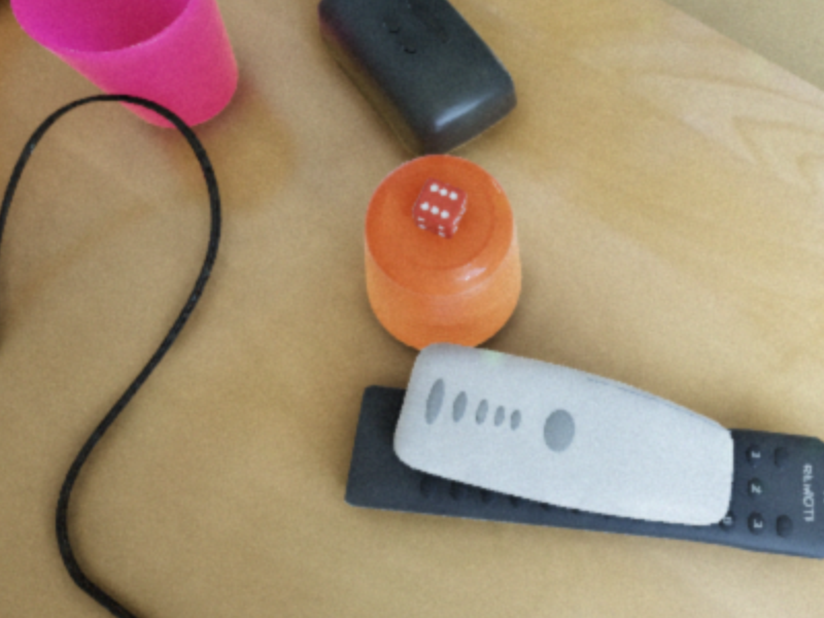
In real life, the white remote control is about 13.1 cm long.
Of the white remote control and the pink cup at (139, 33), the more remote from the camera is the pink cup.
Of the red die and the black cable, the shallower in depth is the red die.
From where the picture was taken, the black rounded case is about 33.0 cm away.
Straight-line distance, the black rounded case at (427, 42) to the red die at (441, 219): 12.9 cm.
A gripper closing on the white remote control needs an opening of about 4.9 cm.
